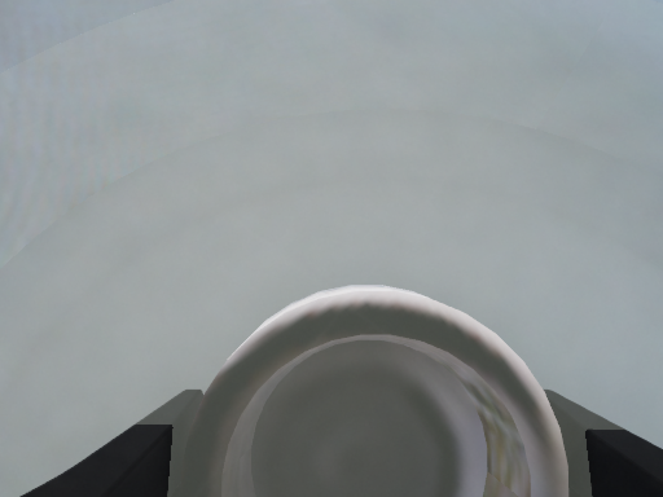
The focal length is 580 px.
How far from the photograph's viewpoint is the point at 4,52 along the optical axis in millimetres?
85

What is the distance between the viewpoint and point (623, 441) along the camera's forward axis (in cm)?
7.1

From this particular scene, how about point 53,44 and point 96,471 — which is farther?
point 53,44

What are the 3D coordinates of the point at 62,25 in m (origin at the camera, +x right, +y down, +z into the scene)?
(-0.040, -0.033, 0.086)

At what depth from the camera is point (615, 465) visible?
68mm

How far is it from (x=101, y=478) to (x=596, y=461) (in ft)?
0.19

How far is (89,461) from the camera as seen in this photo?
0.07 metres

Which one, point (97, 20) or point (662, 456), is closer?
point (662, 456)

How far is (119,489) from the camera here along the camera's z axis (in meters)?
0.06

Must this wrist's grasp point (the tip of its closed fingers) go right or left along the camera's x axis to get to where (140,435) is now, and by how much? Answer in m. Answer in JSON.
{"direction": "left", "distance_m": 0.030}

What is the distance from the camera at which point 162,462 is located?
0.07m

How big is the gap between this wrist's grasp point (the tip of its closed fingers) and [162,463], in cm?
3.7

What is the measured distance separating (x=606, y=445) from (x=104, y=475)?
58 mm

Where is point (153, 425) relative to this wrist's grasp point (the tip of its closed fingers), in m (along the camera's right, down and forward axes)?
(-0.030, -0.006, -0.021)

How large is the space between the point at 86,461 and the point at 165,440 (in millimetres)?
11

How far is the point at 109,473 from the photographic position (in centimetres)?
6.2

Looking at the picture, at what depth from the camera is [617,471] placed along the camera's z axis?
0.07 meters

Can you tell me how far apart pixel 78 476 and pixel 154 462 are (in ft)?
0.04

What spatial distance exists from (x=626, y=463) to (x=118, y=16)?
0.303ft

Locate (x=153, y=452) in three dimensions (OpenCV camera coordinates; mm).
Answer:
(-22, 25, 70)

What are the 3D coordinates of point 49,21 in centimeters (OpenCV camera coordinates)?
(-4.1, -3.3, 8.5)

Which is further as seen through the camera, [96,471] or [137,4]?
[137,4]

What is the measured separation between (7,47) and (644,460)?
101mm

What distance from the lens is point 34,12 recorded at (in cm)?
8.3
